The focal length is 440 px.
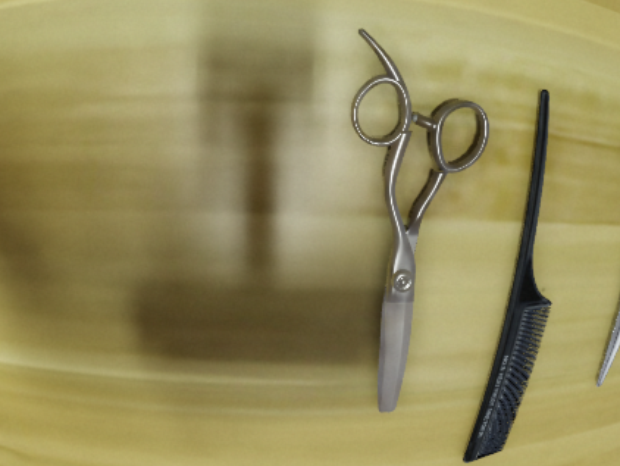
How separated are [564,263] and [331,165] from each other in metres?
0.13

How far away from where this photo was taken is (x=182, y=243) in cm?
17.1

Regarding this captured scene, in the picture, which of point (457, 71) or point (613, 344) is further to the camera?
point (613, 344)

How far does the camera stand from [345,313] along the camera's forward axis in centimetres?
18.7

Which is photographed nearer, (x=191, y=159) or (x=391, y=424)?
(x=191, y=159)

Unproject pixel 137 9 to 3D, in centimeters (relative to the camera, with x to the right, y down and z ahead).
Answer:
(-6.4, -8.5, 14.3)

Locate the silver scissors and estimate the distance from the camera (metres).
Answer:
[398, 300], 0.181 metres

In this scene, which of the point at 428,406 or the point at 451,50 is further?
the point at 428,406

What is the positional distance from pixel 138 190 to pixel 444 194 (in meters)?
0.12

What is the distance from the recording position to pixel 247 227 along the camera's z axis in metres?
0.17

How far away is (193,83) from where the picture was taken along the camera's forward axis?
15.4 centimetres

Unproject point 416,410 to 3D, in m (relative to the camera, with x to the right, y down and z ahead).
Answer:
(0.056, 0.090, 0.207)

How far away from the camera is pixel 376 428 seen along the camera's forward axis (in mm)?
208

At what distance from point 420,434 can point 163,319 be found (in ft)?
0.48

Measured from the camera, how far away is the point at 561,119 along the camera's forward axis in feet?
0.56

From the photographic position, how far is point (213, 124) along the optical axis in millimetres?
159

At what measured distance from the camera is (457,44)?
0.16m

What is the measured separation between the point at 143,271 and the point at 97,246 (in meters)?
0.02

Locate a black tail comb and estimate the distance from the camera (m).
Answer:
(523, 305), 0.191 m
